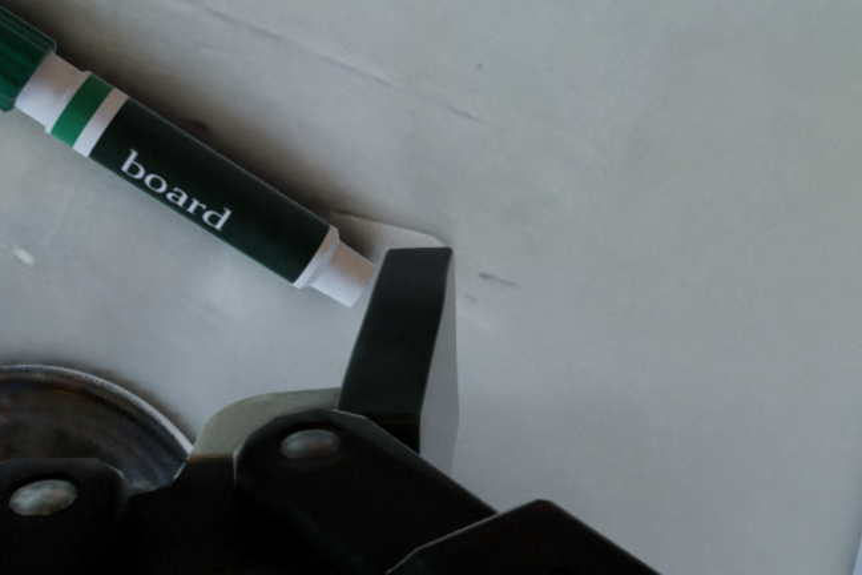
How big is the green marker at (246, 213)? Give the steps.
True size ~ 9.1 cm
Endpoints: (30, 78), (365, 287)
Size in the image = sqrt((365 - 30)**2 + (287 - 78)**2) = 395 px
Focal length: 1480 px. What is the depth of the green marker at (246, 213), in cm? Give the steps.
Distance = focal length * true size / size in the image = 1480 * 9.1 / 395 = 34.1 cm
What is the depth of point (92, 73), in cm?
34.7
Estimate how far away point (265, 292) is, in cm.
37.7
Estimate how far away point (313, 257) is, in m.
0.354
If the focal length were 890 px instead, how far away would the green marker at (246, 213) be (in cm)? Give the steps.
Distance = focal length * true size / size in the image = 890 * 9.1 / 395 = 20.5 cm
